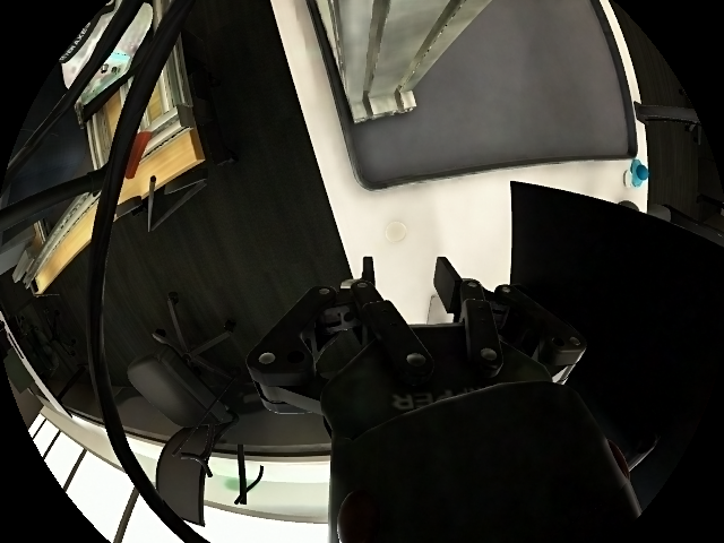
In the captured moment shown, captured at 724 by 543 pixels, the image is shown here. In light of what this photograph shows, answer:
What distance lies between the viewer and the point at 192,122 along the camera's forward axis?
0.945ft

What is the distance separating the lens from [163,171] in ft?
1.045

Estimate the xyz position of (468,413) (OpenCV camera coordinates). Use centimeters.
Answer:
(1.9, 2.5, 3.7)

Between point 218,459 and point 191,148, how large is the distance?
1525 mm

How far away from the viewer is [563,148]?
0.305 m

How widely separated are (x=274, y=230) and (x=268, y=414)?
3.247 feet

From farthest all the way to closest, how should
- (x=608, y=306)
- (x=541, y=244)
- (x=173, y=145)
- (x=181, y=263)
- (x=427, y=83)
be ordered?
(x=181, y=263)
(x=173, y=145)
(x=427, y=83)
(x=541, y=244)
(x=608, y=306)

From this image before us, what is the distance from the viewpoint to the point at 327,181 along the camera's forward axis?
0.337 metres

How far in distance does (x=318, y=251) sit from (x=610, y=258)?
3.463ft

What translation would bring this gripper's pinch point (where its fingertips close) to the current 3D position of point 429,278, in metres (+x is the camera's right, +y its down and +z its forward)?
(0.080, 0.014, 0.230)

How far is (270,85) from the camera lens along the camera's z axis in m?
0.800

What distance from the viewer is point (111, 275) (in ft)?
3.681

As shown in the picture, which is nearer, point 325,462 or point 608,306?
point 608,306

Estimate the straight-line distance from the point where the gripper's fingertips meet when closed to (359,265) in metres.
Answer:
0.221

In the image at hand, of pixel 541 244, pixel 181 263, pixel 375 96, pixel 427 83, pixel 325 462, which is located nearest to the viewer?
pixel 541 244

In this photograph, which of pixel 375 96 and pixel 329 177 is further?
pixel 329 177

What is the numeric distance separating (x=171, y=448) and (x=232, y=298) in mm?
969

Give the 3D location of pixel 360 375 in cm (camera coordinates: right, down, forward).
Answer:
(-0.1, 3.3, 7.6)

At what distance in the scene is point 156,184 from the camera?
1.070 ft

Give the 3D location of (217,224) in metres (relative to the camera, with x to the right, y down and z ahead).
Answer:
(-0.667, -0.217, 1.037)

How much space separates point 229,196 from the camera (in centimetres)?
98.7

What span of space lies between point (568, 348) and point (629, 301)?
11.0 centimetres

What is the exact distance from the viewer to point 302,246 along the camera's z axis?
109.5 cm

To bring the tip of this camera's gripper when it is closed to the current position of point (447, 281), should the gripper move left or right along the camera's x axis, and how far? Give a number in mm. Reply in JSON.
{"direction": "right", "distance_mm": 22}

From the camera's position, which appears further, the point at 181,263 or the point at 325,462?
the point at 181,263

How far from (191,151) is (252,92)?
0.761m

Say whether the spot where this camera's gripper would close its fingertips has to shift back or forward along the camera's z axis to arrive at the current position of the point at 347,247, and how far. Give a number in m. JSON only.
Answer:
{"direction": "forward", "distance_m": 0.205}
